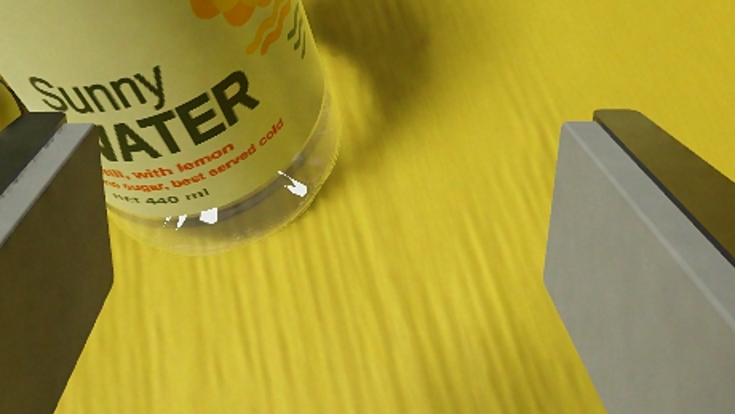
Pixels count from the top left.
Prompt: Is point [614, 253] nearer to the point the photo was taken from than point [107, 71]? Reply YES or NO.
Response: YES

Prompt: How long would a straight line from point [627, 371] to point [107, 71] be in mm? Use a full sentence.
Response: Point [107, 71] lies at a distance from point [627, 371] of about 110 millimetres.

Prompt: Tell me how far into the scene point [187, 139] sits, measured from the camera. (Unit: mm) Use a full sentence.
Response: As far as I can tell, point [187, 139] is 168 millimetres from the camera.

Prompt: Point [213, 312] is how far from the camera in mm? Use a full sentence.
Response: From where the picture was taken, point [213, 312] is about 195 millimetres away.

